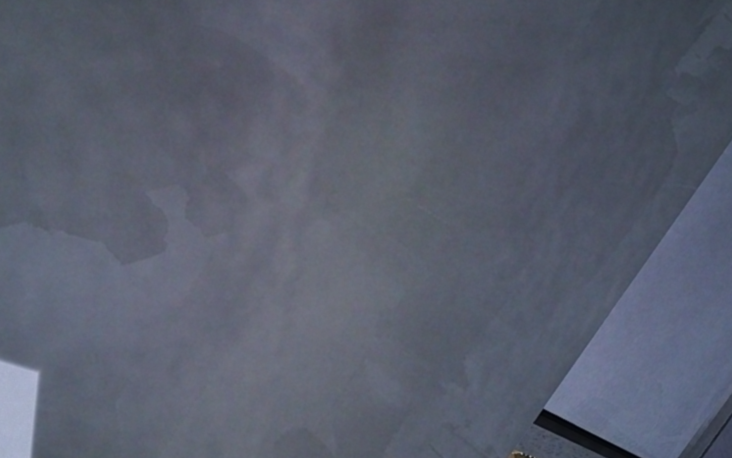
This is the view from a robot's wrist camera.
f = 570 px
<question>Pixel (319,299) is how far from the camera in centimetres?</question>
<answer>14.8cm.</answer>
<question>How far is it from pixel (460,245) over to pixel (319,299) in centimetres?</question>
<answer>4.3cm.</answer>
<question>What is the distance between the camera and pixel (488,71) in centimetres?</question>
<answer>14.6cm.</answer>
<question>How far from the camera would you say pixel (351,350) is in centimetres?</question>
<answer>15.8cm.</answer>
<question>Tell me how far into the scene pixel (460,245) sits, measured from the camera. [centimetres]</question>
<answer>16.2cm.</answer>
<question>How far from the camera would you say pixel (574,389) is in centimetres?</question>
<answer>72.7cm.</answer>
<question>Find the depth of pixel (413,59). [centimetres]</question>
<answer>13.6cm.</answer>
